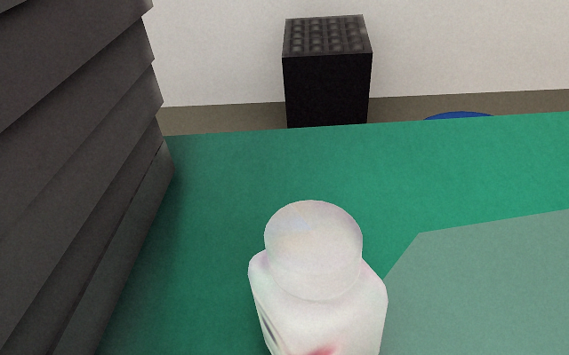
Q1. Is point (132, 240) more remote from the camera than point (292, 335)?
1) No
2) Yes
A1. 2

Q2. Give me the depth of point (484, 126).
1) 0.37 metres
2) 0.19 metres
3) 0.72 metres
4) 0.09 metres
A2. 1

Q3. How far would I have to move to get from point (92, 91) to point (219, 181) in a straight line?
1) 0.15 metres
2) 0.21 metres
A3. 1

Q4. Can you tell if point (92, 91) is closer to the camera than point (167, 269)?
1) Yes
2) No
A4. 1

Q5. Depth estimate for point (219, 181), please.
1) 0.84 metres
2) 0.53 metres
3) 0.33 metres
A5. 3

Q6. How far does the camera sit from point (173, 250)?
1) 2.35 metres
2) 0.57 metres
3) 1.15 metres
4) 0.28 metres
A6. 4

